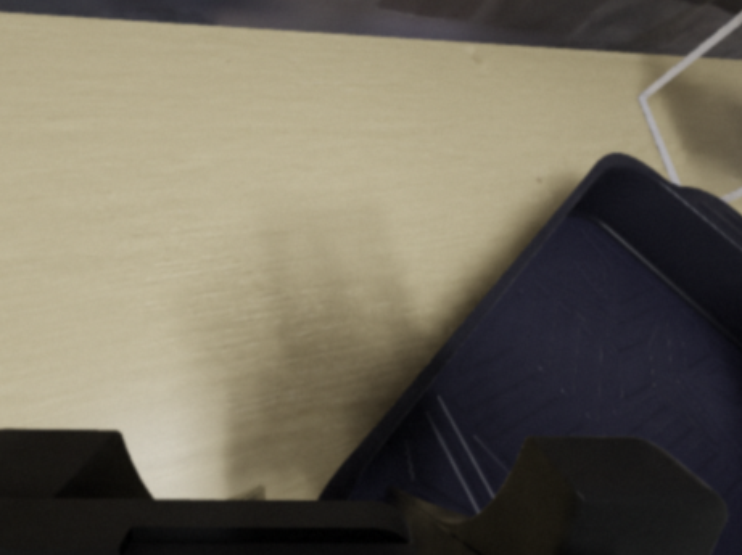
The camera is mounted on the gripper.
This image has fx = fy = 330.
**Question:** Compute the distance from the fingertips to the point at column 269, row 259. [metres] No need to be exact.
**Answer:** Approx. 0.14 meters

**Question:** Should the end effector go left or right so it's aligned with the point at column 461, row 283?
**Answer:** Right

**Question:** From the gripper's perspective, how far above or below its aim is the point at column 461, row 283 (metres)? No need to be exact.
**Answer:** Up: 0.05 meters

